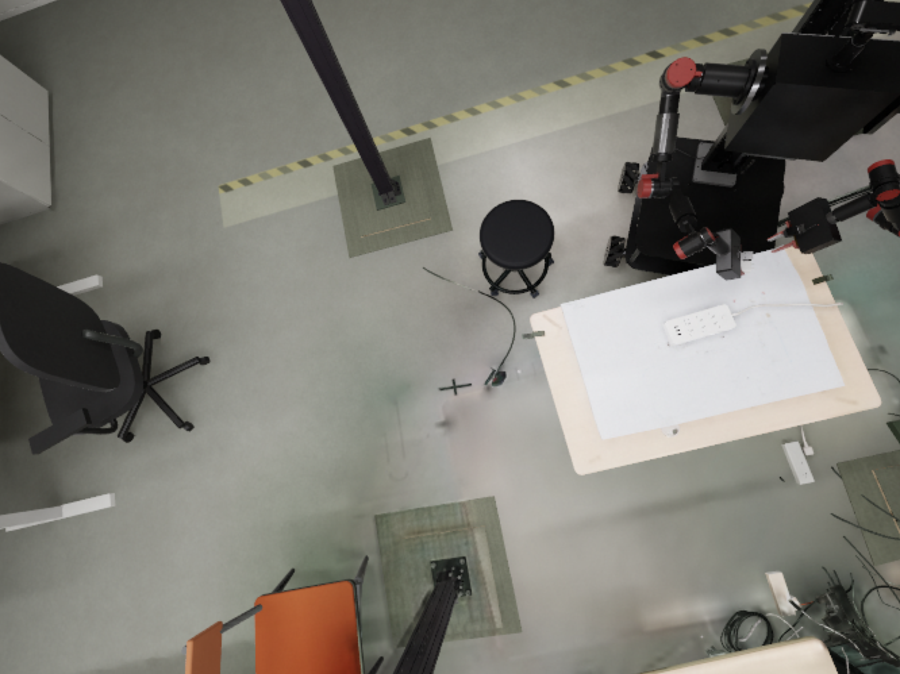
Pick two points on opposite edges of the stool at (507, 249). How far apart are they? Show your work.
Actual span ≈ 28.8 cm
Opposite edges: (482, 249), (551, 249)
Apparent span = 551 − 482 = 69 px
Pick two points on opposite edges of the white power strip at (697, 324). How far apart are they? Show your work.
Actual span ≈ 24.0 cm
Opposite edges: (666, 334), (735, 314)
Apparent span = √((735 − 666)² + (334 − 314)²) = 72 px
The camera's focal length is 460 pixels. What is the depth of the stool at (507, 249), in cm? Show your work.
Depth = focal length × actual span / apparent span = 460 × 28.8 / 69 = 192.0 cm
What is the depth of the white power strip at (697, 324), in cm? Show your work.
Depth = focal length × actual span / apparent span = 460 × 24.0 / 72 = 153.3 cm
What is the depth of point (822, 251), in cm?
218.5
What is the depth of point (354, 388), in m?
2.410
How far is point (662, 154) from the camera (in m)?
1.471
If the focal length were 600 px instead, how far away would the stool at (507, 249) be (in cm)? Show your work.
Depth = focal length × actual span / apparent span = 600 × 28.8 / 69 = 250.4 cm
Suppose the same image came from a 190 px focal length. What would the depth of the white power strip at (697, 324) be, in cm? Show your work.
Depth = focal length × actual span / apparent span = 190 × 24.0 / 72 = 63.3 cm
